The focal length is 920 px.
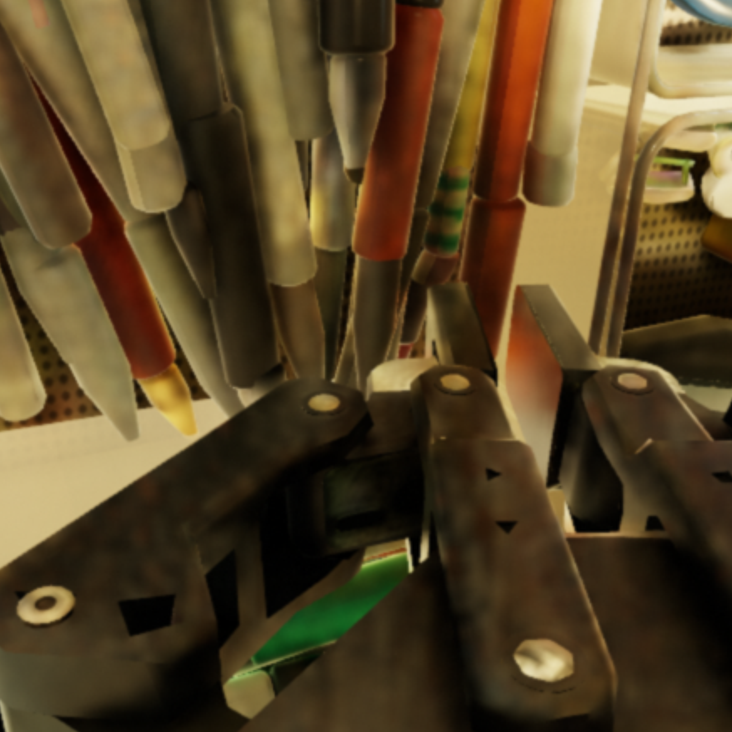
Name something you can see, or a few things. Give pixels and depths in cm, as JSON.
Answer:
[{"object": "pale pen", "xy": [280, 201], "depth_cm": 14.9}]

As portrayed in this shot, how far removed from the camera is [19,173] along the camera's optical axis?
12.9 cm

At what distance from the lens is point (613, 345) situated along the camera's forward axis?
0.18 m

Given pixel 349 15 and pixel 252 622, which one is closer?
pixel 252 622

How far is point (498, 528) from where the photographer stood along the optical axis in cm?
9.1

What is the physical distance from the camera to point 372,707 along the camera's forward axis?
3.11 inches

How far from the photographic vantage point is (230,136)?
0.14 meters

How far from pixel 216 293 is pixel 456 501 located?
75mm

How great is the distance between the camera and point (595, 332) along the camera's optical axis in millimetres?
178

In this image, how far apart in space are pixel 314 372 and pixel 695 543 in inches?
3.56

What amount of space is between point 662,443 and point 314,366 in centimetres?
7.8

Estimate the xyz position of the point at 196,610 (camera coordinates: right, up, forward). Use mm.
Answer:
(-16, -23, 85)

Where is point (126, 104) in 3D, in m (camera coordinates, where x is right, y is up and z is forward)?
(-0.033, 0.036, 0.127)

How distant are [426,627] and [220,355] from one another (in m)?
0.09

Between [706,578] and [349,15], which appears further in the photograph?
[349,15]

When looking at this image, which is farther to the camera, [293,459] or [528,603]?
[293,459]

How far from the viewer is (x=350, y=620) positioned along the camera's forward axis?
197 millimetres

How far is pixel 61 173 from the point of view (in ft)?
0.43
